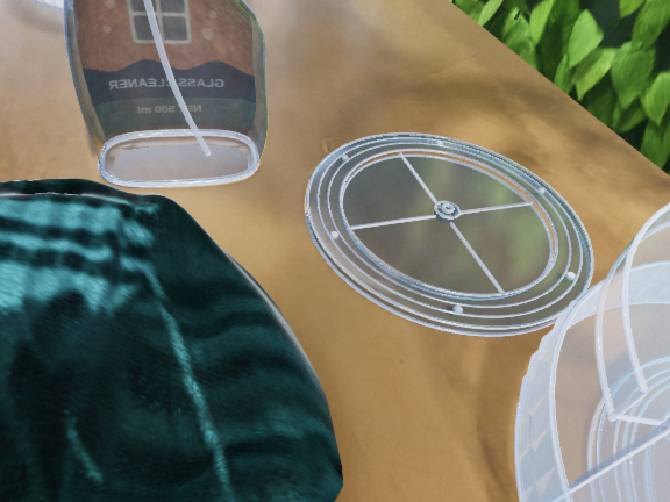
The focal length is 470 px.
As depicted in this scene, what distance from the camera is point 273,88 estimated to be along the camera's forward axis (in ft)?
1.20

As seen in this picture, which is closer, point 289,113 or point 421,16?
point 289,113

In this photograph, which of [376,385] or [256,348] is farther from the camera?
[376,385]

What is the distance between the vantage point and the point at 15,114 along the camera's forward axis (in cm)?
29.3

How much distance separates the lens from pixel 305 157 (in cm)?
30.5

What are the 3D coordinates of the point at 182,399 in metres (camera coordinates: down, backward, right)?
(0.047, -0.146, -0.049)

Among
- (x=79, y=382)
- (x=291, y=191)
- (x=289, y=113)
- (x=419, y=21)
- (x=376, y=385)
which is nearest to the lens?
(x=79, y=382)

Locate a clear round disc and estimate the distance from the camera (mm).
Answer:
[406,235], 263 mm

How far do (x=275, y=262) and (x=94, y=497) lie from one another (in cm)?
13.0

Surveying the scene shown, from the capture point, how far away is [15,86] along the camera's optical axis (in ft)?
1.04

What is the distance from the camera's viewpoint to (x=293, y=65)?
1.304 ft

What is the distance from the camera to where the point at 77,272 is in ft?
0.49

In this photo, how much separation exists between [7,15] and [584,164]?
1.604 ft

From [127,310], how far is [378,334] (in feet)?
0.37

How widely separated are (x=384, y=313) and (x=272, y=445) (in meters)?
0.10

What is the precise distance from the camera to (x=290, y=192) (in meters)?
0.28

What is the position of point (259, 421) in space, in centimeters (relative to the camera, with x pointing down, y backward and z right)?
(5.5, -15.0, -2.4)

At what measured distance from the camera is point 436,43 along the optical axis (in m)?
0.47
